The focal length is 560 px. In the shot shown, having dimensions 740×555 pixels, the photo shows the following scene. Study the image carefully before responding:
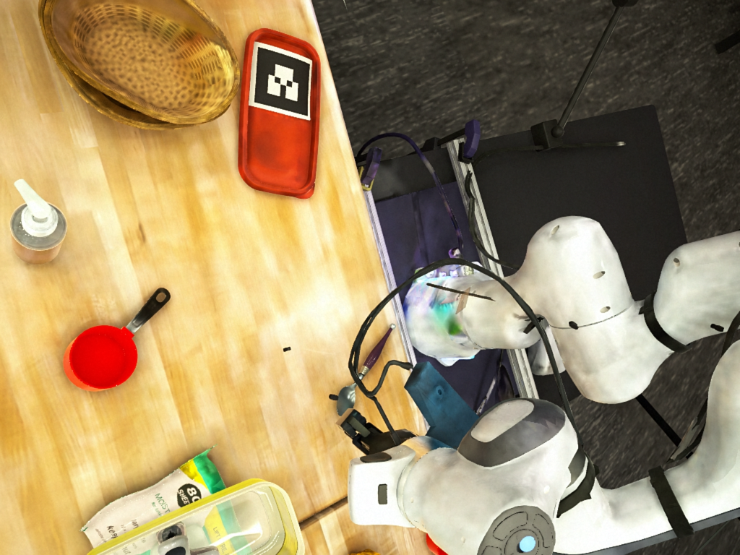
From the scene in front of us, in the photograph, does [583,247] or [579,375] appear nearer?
[583,247]

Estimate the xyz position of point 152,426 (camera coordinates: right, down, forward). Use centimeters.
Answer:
(-27.0, 18.6, 69.2)

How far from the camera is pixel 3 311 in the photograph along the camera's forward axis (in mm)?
622

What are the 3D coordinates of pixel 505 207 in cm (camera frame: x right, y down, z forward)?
(29.0, -14.9, 119.1)

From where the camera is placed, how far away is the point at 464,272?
0.999 metres

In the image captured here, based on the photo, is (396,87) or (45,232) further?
(396,87)

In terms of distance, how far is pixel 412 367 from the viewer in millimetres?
622

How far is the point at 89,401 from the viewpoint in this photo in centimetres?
65.8

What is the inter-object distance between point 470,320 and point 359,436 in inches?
10.23

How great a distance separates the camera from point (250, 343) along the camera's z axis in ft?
2.517

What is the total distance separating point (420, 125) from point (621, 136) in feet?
3.149

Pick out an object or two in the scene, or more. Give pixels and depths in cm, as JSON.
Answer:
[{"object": "purple handled spoon", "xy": [370, 358], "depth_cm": 84.9}, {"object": "red measuring cup", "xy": [100, 363], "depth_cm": 65.8}, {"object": "red rectangular tray", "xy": [276, 135], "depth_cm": 81.4}, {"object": "brown wicker basket", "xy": [167, 66], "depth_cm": 71.8}]

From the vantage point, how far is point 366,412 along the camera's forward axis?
2.799ft

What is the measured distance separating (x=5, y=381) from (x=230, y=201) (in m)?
0.341

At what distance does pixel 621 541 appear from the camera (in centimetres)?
53.6

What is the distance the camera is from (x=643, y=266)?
4.678 feet

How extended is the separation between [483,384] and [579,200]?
528 mm

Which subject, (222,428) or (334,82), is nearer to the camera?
(222,428)
